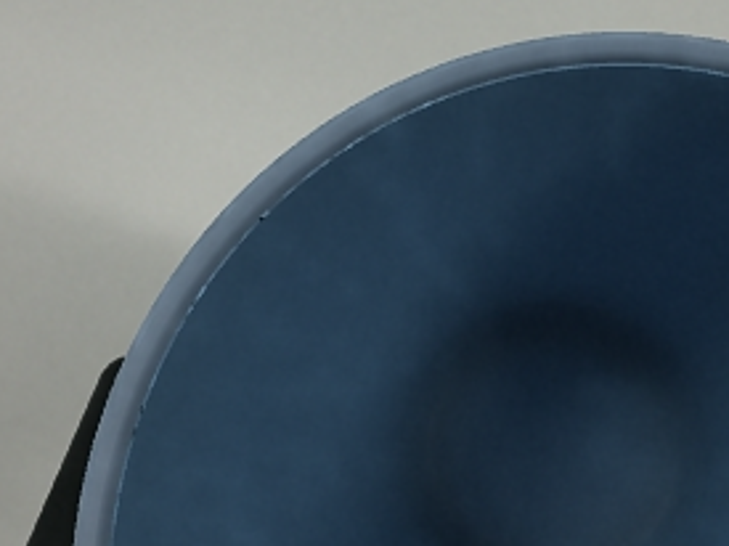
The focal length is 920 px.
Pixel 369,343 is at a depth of 12.5 cm.
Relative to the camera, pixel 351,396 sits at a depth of 12.9 cm.
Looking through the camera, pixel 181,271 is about 6.7 cm away.
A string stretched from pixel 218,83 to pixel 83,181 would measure 5.4 cm.
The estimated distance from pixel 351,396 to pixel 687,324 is 5.3 cm.
